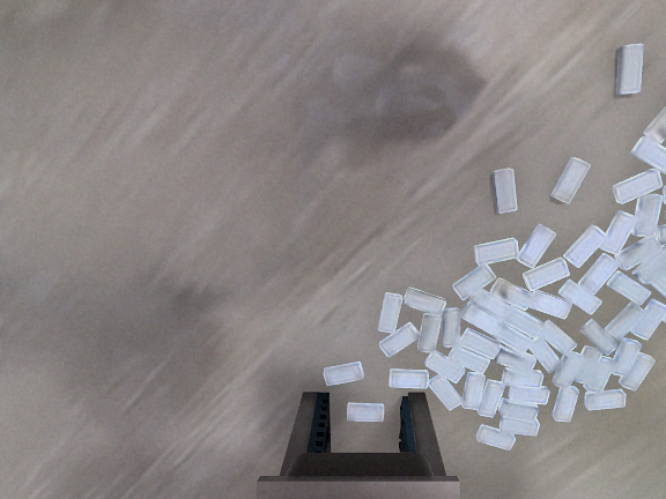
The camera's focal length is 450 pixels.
From where the picture was taken, point (409, 399) is about 5.8 inches away.
From where the picture was taken, point (645, 206) is about 4.9 inches away.
The picture puts the whitish rectangular block seen at (377, 415) at a depth of 6.0 inches.
Seen from the camera, the pale blue rectangular block seen at (642, 358) lies at a depth of 5.4 inches.
The scene depth at point (658, 259) is 5.1 inches.
Point (453, 330) appears at a camera distance of 5.5 inches.
Straight-line distance, the pale blue rectangular block seen at (642, 358) to the whitish rectangular block seen at (377, 415): 3.5 inches.
